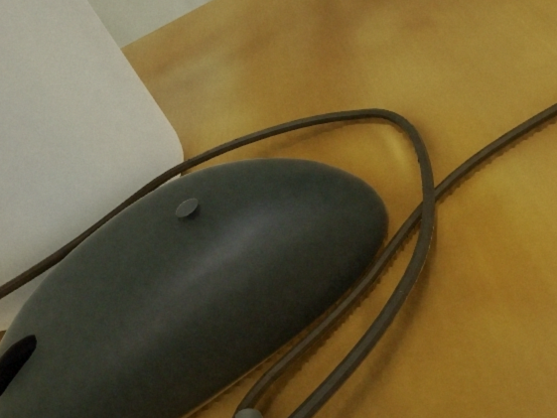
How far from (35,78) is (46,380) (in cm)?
7.8

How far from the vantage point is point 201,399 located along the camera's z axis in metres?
0.125

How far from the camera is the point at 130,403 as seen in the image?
11.9 cm

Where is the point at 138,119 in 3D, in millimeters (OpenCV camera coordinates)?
(-44, -28, 184)

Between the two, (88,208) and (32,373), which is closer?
(32,373)

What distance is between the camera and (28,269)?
0.160 meters

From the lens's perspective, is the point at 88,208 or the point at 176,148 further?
the point at 176,148

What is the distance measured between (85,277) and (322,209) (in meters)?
0.056

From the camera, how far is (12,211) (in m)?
0.157

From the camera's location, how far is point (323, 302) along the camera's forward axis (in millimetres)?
129

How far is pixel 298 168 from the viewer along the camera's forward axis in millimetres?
140

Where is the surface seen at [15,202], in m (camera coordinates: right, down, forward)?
(-0.070, -0.002, 0.156)

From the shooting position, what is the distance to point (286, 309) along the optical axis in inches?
4.91

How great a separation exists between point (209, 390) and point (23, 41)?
0.100 meters

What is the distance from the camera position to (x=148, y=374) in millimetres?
119

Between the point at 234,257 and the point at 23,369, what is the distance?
52 mm

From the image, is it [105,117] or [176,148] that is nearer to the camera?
[105,117]
